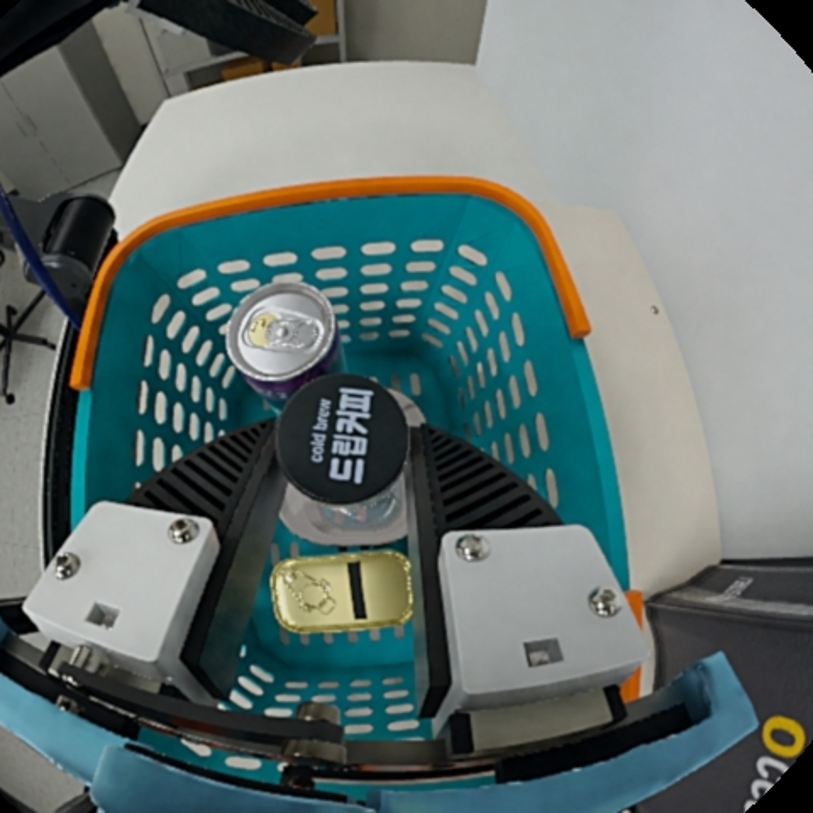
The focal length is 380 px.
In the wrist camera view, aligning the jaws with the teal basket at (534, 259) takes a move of 0.10 m to the right and 0.06 m up.
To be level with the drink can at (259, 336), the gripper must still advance 0.06 m.
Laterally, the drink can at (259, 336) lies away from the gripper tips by 0.05 m to the left.
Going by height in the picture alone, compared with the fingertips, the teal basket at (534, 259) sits higher.
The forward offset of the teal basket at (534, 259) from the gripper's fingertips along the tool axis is 0.09 m.
